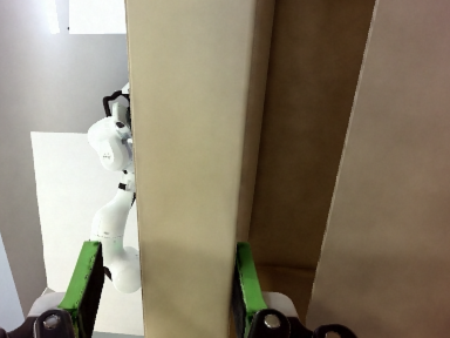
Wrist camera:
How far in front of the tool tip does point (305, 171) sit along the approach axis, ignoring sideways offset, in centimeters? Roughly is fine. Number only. 18
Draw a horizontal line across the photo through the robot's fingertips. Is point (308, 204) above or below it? Above
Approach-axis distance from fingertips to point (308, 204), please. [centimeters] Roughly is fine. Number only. 17
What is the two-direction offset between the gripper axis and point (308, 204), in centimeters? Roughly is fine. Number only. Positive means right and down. 14, 9
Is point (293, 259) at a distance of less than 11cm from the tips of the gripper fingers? No
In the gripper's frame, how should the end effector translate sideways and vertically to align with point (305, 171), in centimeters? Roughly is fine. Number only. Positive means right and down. 13, 5
